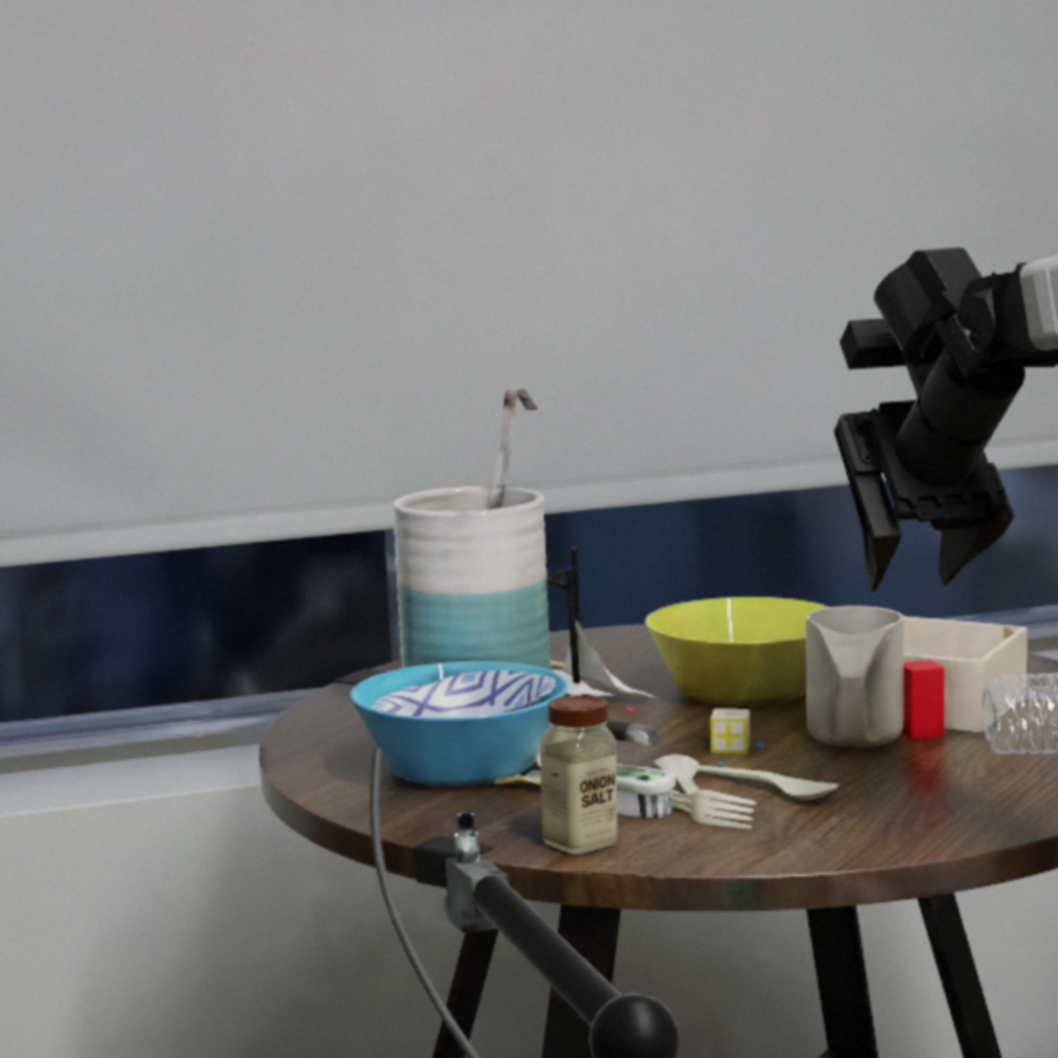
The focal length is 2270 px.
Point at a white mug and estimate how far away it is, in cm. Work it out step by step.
Location: (868, 670)
Endpoints: (807, 676), (902, 676)
Size in pixels = 902 - 807 = 95 px
Actual size: about 7.7 cm
Depth = focal length * actual size / size in pixels = 2270 * 7.7 / 95 = 184.0 cm
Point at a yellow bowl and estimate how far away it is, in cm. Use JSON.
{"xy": [762, 645], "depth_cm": 194.3}
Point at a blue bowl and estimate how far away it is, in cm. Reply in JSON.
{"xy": [437, 743], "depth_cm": 175.9}
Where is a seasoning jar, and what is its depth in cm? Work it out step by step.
Location: (592, 754)
Endpoints: (578, 727), (578, 854)
Size in pixels = 854 - 727 = 127 px
Actual size: about 9.2 cm
Depth = focal length * actual size / size in pixels = 2270 * 9.2 / 127 = 164.4 cm
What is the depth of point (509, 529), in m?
1.91
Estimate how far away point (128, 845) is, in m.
2.47
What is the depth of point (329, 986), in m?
2.56
